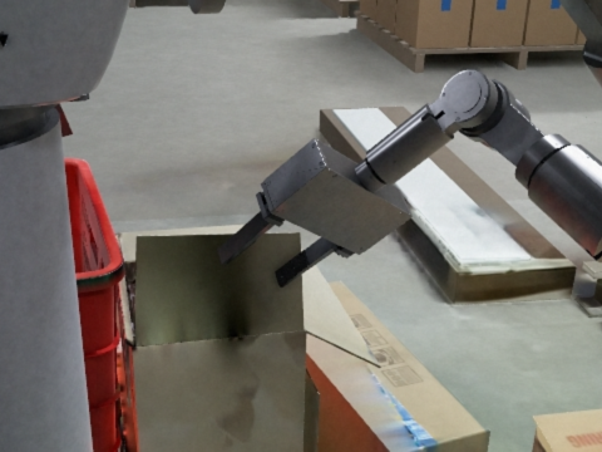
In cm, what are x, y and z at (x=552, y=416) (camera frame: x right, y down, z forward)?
(27.9, 21.1, 93.2)

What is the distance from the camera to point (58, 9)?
18.24 inches

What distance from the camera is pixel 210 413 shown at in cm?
107.8

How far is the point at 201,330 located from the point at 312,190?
266mm

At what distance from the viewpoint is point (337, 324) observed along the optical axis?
1.17m

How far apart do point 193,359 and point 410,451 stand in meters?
0.38

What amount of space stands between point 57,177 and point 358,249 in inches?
19.25

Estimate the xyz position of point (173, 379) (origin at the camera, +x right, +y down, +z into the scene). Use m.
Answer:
(-0.162, 0.196, 1.044)

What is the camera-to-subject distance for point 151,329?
1016 millimetres

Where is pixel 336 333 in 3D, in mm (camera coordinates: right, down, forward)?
(49, 146, 1128)

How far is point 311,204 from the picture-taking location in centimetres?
89.6

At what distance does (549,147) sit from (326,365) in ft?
2.30

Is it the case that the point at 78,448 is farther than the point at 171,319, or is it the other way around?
the point at 171,319

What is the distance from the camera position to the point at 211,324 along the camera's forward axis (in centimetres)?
103.2

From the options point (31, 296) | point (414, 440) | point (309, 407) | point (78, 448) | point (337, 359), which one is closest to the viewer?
point (31, 296)

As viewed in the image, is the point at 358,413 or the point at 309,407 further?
the point at 358,413

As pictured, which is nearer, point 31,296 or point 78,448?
point 31,296

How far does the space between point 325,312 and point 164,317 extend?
26.6cm

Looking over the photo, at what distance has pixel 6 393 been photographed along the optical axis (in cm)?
57.4

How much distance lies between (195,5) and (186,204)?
217.2 cm

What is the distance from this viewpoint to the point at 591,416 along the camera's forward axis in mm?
934

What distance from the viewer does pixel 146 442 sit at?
1.07 metres

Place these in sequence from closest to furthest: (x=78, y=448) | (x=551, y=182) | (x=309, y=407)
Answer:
(x=78, y=448), (x=551, y=182), (x=309, y=407)
